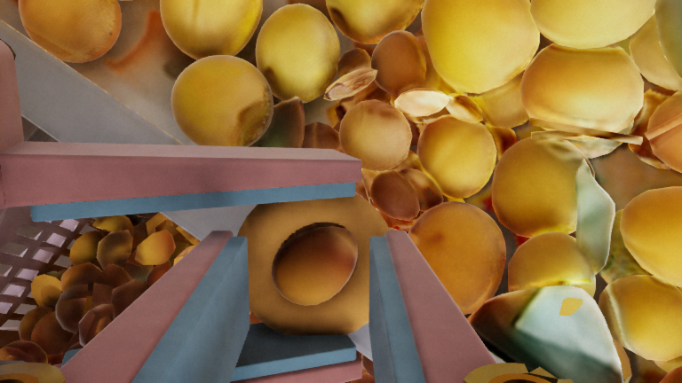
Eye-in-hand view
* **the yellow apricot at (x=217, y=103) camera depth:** 0.201 m.
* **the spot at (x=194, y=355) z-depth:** 0.072 m.
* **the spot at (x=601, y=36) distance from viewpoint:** 0.164 m.
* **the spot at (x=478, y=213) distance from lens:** 0.199 m.
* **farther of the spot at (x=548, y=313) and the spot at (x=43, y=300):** The spot at (x=43, y=300).
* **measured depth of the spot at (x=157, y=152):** 0.109 m.
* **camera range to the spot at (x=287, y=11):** 0.215 m.
